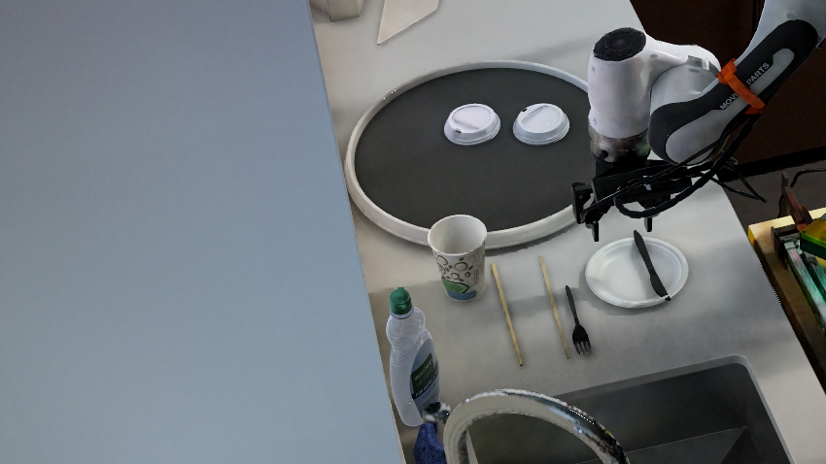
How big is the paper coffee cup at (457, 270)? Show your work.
True span ≈ 13.4 cm
Endpoints: (457, 214), (457, 302)
Span in pixels = 302 - 214 = 88 px
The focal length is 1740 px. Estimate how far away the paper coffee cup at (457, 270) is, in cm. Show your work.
Depth = focal length * true span / span in pixels = 1740 * 13.4 / 88 = 265.0 cm
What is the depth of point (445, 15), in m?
3.146
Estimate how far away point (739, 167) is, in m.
4.060
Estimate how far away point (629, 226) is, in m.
2.698
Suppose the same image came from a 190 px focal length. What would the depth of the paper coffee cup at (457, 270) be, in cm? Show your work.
Depth = focal length * true span / span in pixels = 190 * 13.4 / 88 = 28.9 cm
